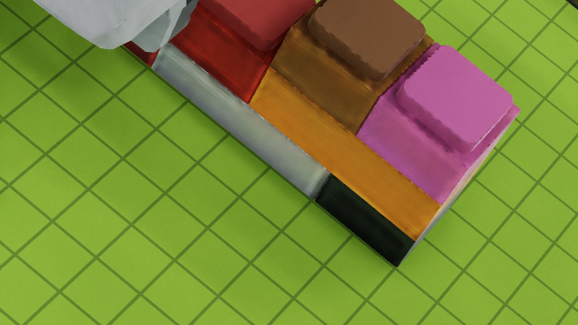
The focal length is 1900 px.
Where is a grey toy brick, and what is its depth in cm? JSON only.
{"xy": [194, 86], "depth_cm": 56.8}
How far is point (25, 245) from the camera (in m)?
0.521
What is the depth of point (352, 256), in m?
0.560
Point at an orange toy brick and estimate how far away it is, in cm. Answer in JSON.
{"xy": [311, 120], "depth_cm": 54.9}
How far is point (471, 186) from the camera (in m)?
0.594
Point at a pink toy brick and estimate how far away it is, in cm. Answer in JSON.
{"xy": [449, 124], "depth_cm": 52.5}
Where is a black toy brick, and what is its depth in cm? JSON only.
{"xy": [339, 202], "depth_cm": 56.2}
